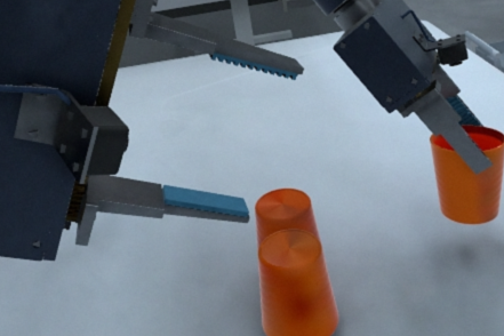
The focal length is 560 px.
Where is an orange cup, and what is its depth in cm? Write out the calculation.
Location: (287, 316)
Edges: (260, 290), (331, 286)
Apparent span = √((331 − 260)² + (290 − 286)²) = 71 px
Physical span ≈ 6.0 cm
Depth = focal length × physical span / apparent span = 560 × 6.0 / 71 = 47.3 cm
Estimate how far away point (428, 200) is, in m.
0.636
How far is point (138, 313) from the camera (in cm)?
53.8
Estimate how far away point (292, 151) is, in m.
0.793
